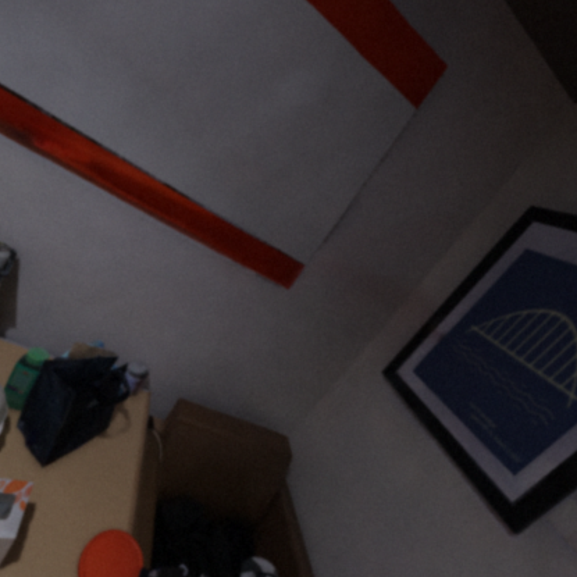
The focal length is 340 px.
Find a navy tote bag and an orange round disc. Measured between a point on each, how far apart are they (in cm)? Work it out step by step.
Navy tote bag: pixel (71, 392), depth ≈ 88.4 cm
Orange round disc: pixel (102, 569), depth ≈ 80.9 cm
Gap across the image ≈ 42.0 cm
Depth gap = 88.4 - 80.9 = 7.5 cm
Total distance = √(gap across the image² + depth gap²) = √(42.0² + 7.5²) = 42.7 cm
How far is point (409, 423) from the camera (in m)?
1.210
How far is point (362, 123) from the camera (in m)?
1.102
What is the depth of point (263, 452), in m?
1.446
